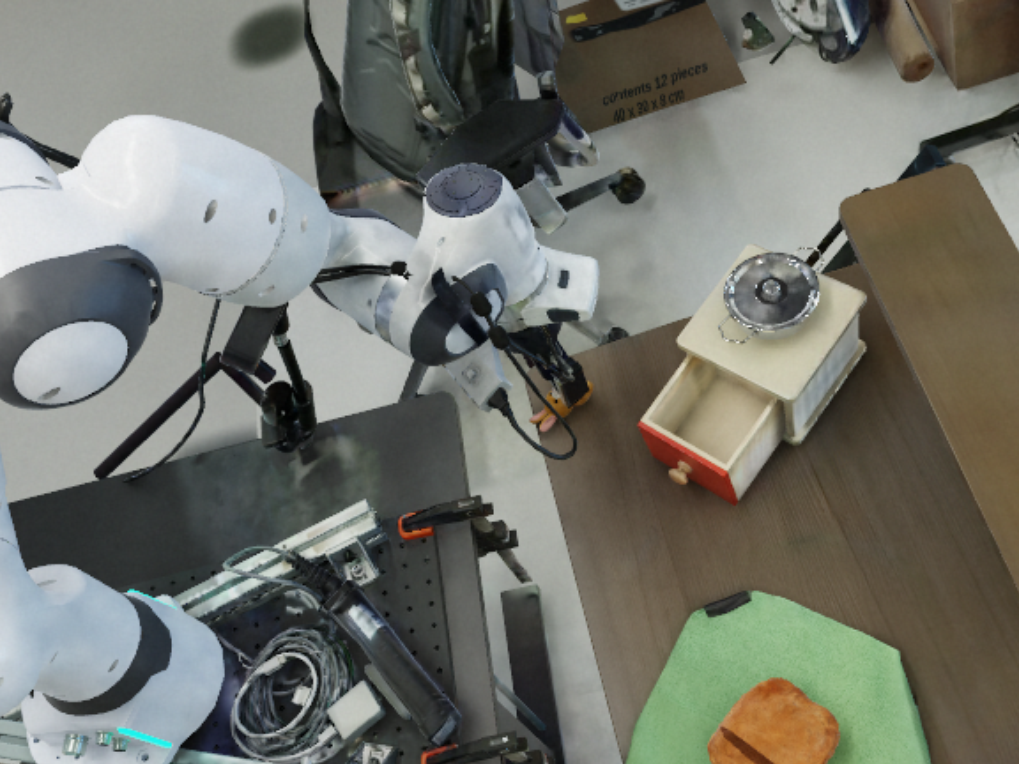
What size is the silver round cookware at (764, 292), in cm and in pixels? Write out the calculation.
Actual size ~ 9.6 cm
Opposite edges: (725, 292), (818, 292)
Size in the image = 818 - 725 = 93 px
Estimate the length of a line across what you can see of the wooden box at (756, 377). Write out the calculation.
Actual size ~ 18.4 cm
Opposite edges: (685, 327), (817, 420)
Size in the image = sqrt((817 - 685)**2 + (420 - 327)**2) = 161 px
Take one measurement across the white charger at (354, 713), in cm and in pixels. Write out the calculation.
Actual size ~ 5.2 cm
Opposite edges: (337, 728), (376, 694)
Size in the image = sqrt((376 - 337)**2 + (728 - 694)**2) = 52 px
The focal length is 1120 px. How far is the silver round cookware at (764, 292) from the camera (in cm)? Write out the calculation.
Depth = focal length * actual size / size in the image = 1120 * 9.6 / 93 = 115.6 cm
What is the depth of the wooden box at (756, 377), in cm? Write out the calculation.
Depth = focal length * actual size / size in the image = 1120 * 18.4 / 161 = 128.0 cm
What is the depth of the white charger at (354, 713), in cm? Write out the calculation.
Depth = focal length * actual size / size in the image = 1120 * 5.2 / 52 = 112.0 cm
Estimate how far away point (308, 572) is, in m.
1.210
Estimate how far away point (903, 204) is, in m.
1.217
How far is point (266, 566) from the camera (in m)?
1.251
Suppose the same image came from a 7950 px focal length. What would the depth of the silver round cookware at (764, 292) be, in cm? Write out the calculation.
Depth = focal length * actual size / size in the image = 7950 * 9.6 / 93 = 820.6 cm
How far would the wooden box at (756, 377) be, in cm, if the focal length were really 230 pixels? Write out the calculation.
Depth = focal length * actual size / size in the image = 230 * 18.4 / 161 = 26.3 cm
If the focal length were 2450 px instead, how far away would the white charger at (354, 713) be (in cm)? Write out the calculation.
Depth = focal length * actual size / size in the image = 2450 * 5.2 / 52 = 245.0 cm
